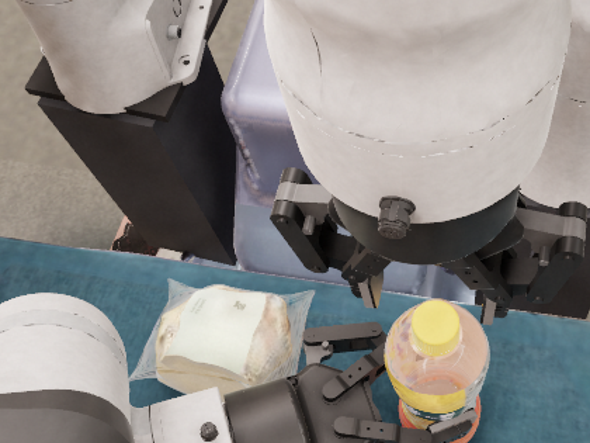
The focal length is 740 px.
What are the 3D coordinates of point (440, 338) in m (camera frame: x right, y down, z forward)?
(0.083, 0.067, 0.419)

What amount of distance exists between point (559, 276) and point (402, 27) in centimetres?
19.1

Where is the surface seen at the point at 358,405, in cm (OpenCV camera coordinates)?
(4.5, 13.0, 51.9)

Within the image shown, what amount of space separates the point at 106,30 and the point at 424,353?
493 millimetres

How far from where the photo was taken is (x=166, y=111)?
821 millimetres

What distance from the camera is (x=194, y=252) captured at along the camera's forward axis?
3.689 feet

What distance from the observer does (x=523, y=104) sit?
0.195 metres

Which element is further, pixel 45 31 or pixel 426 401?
pixel 45 31

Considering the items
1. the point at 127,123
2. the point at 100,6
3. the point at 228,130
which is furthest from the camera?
the point at 228,130

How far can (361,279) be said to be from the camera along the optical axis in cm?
36.9

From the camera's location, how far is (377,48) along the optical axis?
17.2cm

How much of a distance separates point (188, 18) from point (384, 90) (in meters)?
0.730

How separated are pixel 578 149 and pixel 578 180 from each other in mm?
42

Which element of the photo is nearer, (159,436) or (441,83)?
(441,83)

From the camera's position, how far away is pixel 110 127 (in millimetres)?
861

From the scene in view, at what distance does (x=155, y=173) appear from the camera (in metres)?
0.928

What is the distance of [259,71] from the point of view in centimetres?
79.8

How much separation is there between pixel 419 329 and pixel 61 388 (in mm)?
193

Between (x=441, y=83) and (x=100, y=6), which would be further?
(x=100, y=6)

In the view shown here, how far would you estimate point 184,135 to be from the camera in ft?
2.948

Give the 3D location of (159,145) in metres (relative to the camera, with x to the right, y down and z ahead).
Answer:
(-0.148, -0.083, 0.859)

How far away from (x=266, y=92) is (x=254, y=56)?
49mm

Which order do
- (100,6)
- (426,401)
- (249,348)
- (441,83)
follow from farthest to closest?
(100,6), (249,348), (426,401), (441,83)
